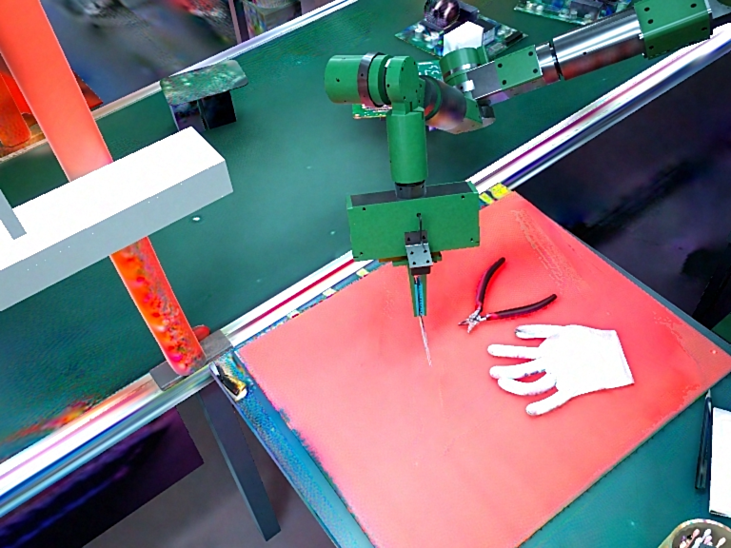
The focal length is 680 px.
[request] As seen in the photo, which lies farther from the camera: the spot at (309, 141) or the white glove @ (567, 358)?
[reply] Of the spot at (309, 141) and the white glove @ (567, 358), the more remote from the camera is the spot at (309, 141).
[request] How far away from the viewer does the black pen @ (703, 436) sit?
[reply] The black pen @ (703, 436) sits 822 mm from the camera.
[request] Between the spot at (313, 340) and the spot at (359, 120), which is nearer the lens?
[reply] Weighing the spot at (359, 120) against the spot at (313, 340) for camera distance, the nearer is the spot at (313, 340).
